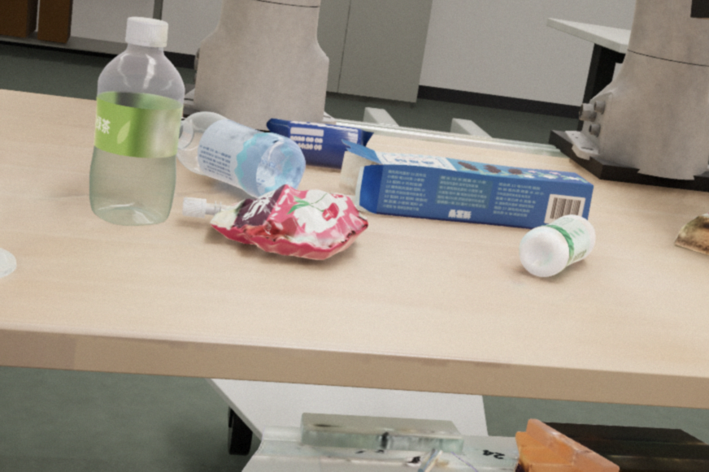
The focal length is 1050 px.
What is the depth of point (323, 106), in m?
1.235
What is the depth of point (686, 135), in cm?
129.2
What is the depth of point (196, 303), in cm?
68.6
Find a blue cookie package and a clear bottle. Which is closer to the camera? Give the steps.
Blue cookie package: at (416, 178), depth ≈ 96.6 cm
Clear bottle: at (123, 194), depth ≈ 80.1 cm
Comparison: 80.1 < 96.6
Closer to the camera: clear bottle
